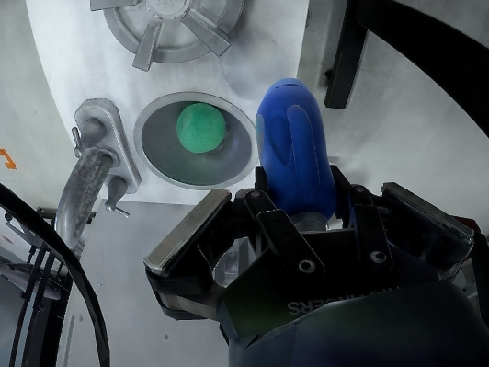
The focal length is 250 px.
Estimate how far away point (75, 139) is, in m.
0.21
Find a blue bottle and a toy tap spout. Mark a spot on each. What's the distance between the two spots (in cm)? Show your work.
Blue bottle: pixel (286, 118), depth ≈ 15.5 cm
Toy tap spout: pixel (88, 178), depth ≈ 17.7 cm
Offset across the image ≈ 16.3 cm
Depth offset = 17.7 - 15.5 = 2.2 cm
Distance = sqrt(offset across the image^2 + depth offset^2) = sqrt(16.3^2 + 2.2^2) = 16.4 cm
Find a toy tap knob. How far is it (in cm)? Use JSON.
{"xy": [91, 131], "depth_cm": 23.8}
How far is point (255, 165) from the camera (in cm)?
33.4
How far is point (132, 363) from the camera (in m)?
0.21
